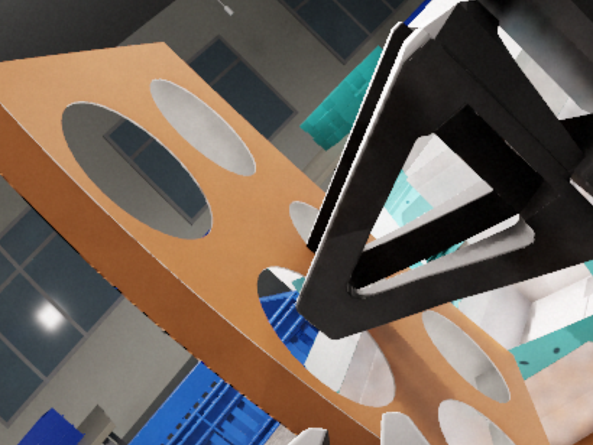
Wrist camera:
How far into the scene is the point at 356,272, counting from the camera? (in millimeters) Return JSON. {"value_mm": 186}
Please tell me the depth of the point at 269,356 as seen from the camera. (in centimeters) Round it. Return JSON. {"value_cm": 12}
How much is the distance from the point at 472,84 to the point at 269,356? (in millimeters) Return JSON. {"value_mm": 68}
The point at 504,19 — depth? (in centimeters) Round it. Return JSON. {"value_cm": 18}
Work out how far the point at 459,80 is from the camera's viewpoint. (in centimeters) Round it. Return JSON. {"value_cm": 13}
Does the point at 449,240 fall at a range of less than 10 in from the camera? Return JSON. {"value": true}
